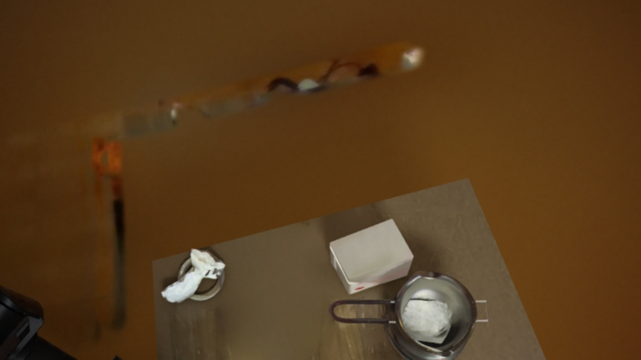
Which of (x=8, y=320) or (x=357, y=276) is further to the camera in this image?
(x=357, y=276)

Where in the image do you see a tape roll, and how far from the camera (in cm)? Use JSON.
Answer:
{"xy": [197, 297], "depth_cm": 115.7}

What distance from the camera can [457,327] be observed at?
102.5cm

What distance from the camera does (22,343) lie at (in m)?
0.853

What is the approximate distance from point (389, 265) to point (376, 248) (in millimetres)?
39

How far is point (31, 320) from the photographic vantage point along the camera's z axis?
0.857m

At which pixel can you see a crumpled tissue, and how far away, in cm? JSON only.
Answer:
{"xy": [208, 267], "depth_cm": 115.7}

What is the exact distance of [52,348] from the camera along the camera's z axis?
899 mm

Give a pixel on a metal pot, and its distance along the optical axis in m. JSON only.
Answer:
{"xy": [440, 331], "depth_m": 1.023}

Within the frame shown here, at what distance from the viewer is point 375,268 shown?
3.433ft

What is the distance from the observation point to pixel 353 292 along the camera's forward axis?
1149 mm

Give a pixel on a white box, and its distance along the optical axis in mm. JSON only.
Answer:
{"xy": [358, 272], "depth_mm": 1044}

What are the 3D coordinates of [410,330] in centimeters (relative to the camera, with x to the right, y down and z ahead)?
(16.2, 27.2, 101.8)

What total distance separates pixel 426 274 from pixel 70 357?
615 millimetres

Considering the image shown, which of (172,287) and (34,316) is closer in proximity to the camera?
(34,316)

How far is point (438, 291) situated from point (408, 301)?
59 mm

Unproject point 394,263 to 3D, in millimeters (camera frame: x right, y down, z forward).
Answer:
(137, 156, 1051)

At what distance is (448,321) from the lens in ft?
3.388

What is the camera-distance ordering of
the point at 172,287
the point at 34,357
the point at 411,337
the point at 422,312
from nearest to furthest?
1. the point at 34,357
2. the point at 411,337
3. the point at 422,312
4. the point at 172,287

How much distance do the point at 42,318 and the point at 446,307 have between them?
2.248 feet

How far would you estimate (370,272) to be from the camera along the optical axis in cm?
104.8
